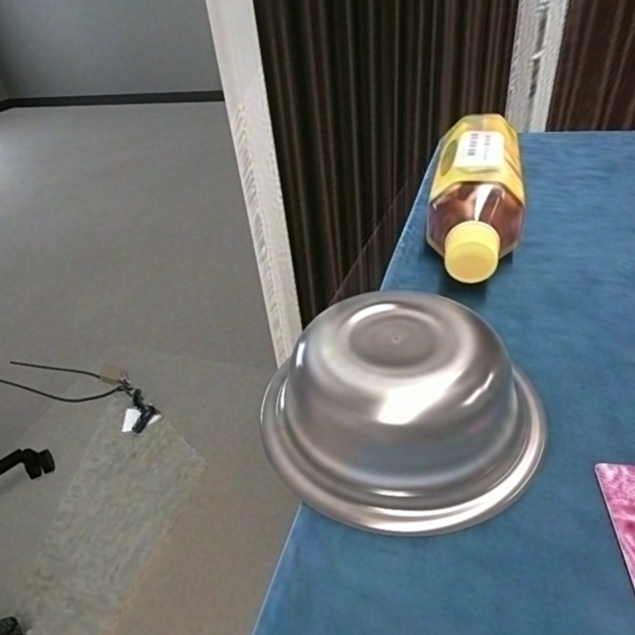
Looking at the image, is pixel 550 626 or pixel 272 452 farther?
pixel 272 452

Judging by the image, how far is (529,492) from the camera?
19.6 centimetres

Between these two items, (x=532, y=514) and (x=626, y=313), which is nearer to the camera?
(x=532, y=514)

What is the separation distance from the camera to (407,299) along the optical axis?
23.6 cm

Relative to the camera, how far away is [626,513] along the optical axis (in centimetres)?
18.3

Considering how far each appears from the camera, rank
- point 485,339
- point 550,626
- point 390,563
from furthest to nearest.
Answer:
point 485,339 > point 390,563 > point 550,626

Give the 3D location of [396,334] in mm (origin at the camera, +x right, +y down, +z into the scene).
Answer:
(35, 8, 217)

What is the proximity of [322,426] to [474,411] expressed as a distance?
0.06 metres

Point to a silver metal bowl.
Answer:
(427, 377)

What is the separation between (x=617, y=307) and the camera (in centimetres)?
28.3

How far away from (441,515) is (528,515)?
3.3cm

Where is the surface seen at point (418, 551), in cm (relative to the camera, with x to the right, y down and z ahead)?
(3.8, 8.7, 18.1)

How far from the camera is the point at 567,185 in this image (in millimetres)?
423

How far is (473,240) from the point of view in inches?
10.74

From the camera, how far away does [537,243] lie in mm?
350

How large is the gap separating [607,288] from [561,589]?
0.646 feet

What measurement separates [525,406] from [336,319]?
0.10 metres

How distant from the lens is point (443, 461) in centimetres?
18.7
